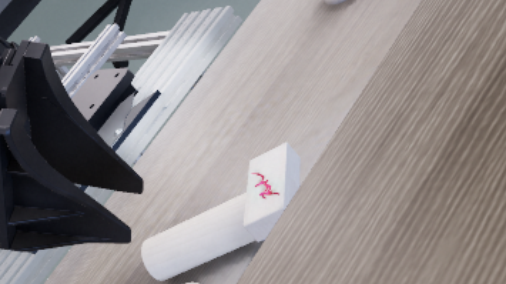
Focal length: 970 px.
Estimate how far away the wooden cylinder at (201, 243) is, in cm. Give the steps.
True span ≈ 2.9 cm
Edge pixels: (190, 218), (209, 259)
Apparent span = √((209 − 190)² + (259 − 218)²) = 45 px
Distance from the camera = focal length × true span / apparent span = 970 × 2.9 / 45 = 62.5 cm
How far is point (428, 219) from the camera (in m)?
0.330
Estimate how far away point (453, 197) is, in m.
0.329
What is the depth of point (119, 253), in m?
0.734
